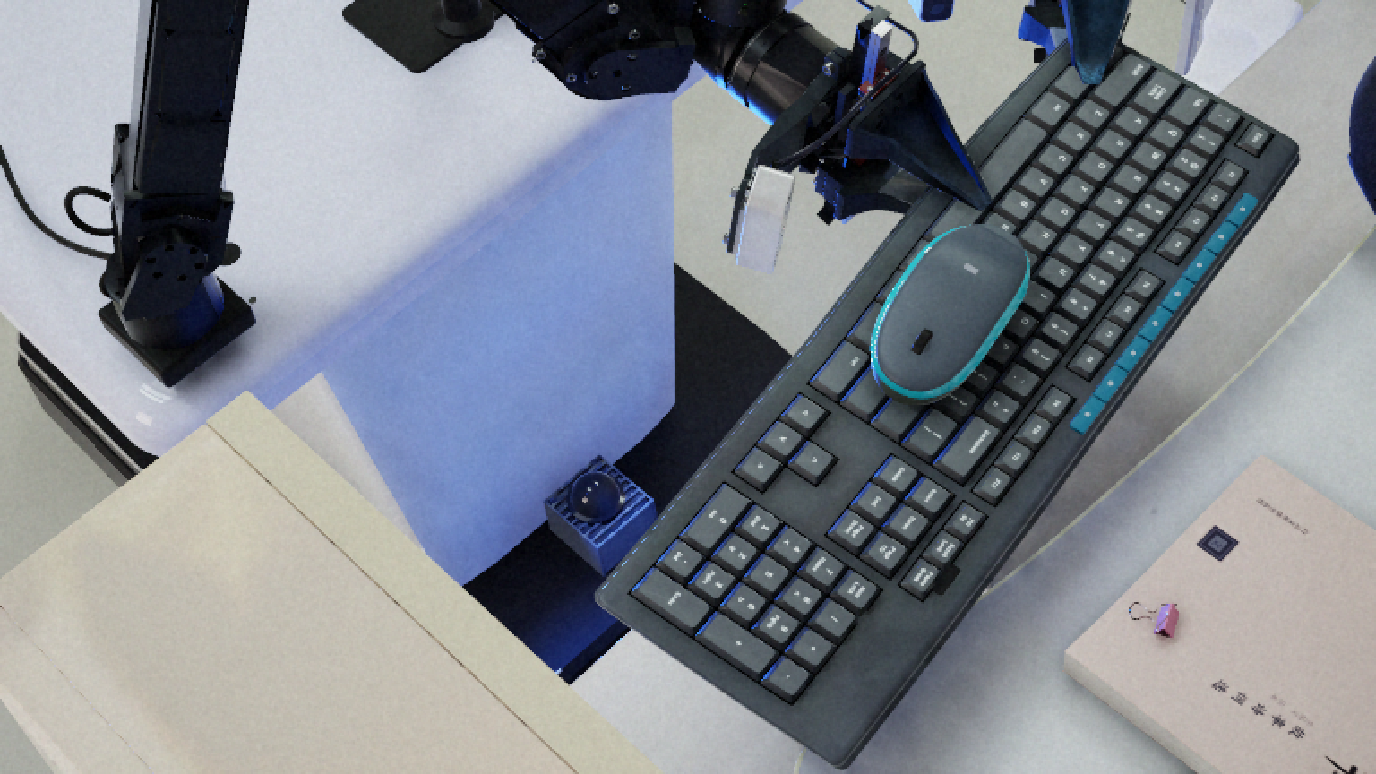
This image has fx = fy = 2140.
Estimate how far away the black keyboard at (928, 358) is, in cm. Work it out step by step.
Actual span ~ 15.0 cm
Edge pixels: (842, 292), (1072, 471)
Span in the image = sqrt((1072 - 842)**2 + (471 - 292)**2) = 291 px
Depth = focal length * actual span / span in the image = 2140 * 15.0 / 291 = 110.3 cm
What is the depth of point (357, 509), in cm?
62.4
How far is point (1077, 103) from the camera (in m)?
1.173
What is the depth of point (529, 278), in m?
1.688
